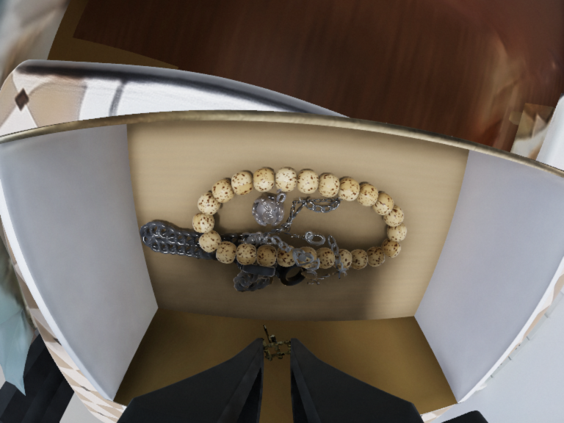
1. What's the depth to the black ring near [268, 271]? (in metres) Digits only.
0.110
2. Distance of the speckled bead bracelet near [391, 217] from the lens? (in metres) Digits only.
0.107
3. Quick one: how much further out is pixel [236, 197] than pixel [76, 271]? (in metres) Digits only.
0.042
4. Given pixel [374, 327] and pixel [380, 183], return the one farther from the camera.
pixel [374, 327]
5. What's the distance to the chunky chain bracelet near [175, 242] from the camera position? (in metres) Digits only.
0.117
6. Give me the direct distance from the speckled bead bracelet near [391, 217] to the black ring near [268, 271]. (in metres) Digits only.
0.060
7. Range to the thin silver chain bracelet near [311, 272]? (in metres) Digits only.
0.115
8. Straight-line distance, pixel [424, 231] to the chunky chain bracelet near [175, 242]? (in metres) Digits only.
0.128
